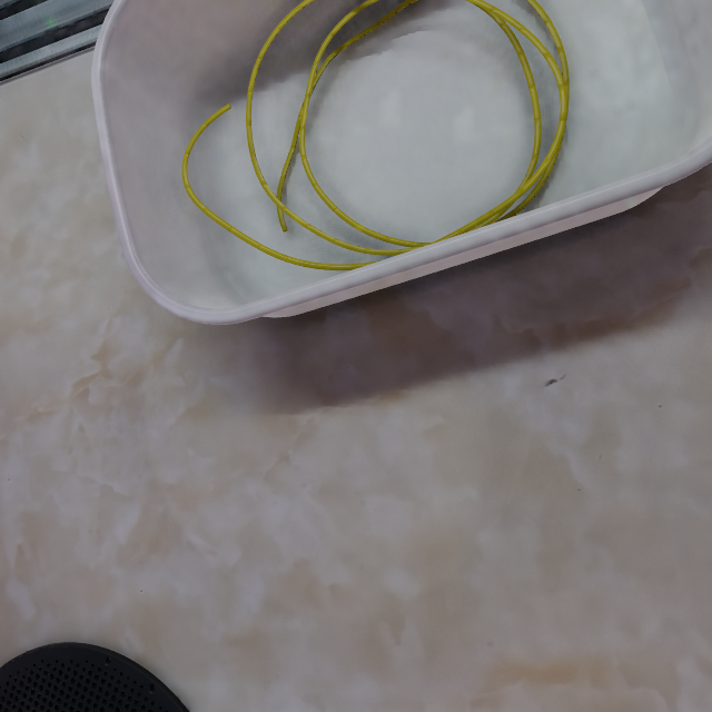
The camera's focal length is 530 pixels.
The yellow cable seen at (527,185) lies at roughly 213 millimetres from the camera.
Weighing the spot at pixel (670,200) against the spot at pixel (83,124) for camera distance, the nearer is the spot at pixel (670,200).
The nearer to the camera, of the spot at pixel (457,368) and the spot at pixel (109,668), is the spot at pixel (457,368).
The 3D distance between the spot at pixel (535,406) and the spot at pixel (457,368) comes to 38 millimetres.
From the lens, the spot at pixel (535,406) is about 232 millimetres away.
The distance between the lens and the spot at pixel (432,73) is 253 millimetres.
